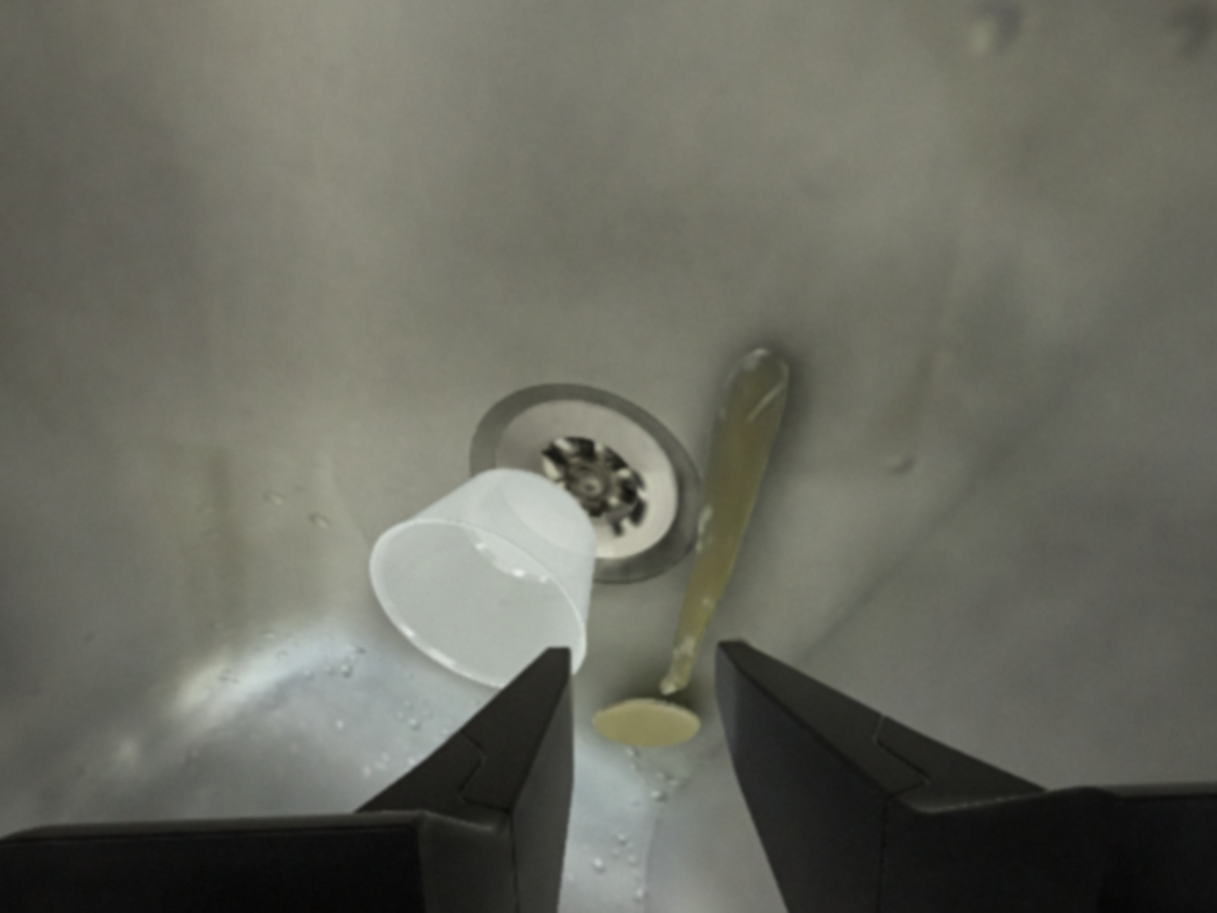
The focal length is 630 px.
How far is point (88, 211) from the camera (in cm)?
15.5
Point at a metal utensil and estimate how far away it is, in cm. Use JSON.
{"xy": [729, 503], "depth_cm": 16.9}
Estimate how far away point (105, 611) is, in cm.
23.2
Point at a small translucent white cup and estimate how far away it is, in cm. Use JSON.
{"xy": [503, 525], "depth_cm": 16.8}
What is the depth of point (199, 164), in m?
0.16
